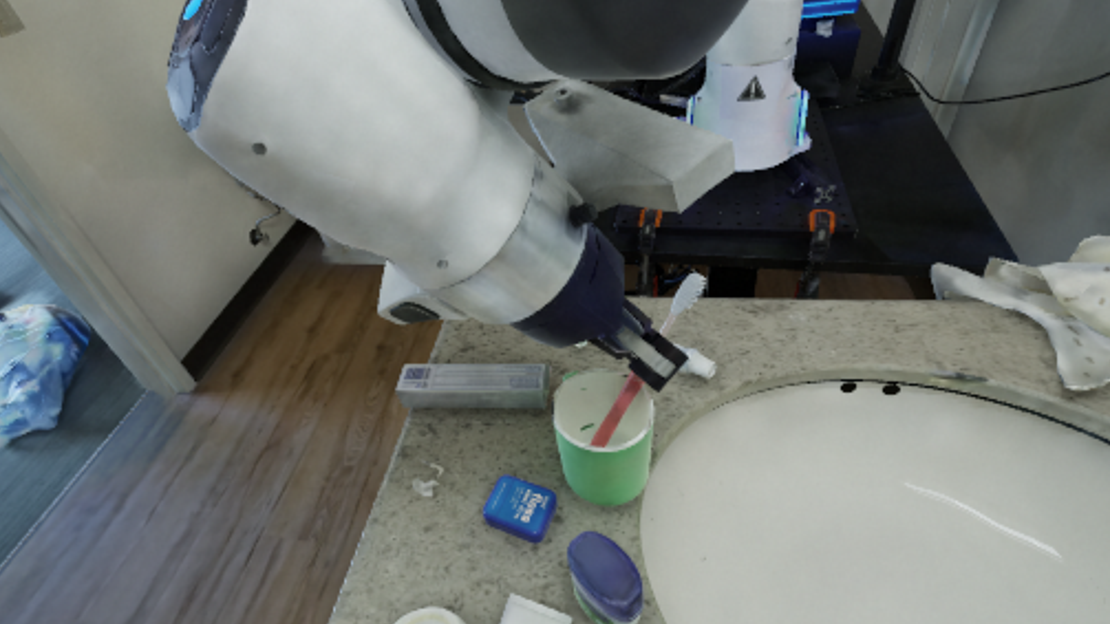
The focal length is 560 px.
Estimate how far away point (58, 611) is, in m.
1.354
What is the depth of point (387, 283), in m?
0.321
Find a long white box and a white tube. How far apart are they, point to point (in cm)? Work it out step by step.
Long white box: pixel (488, 389), depth ≈ 52.3 cm
White tube: pixel (521, 620), depth ≈ 38.1 cm
Difference in the image plane ≈ 13.5 cm
Depth difference = 52.3 − 38.1 = 14.2 cm
Distance = √(difference in the image plane² + depth difference²) = √(13.5² + 14.2²) = 19.6 cm
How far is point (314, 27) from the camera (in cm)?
17.0
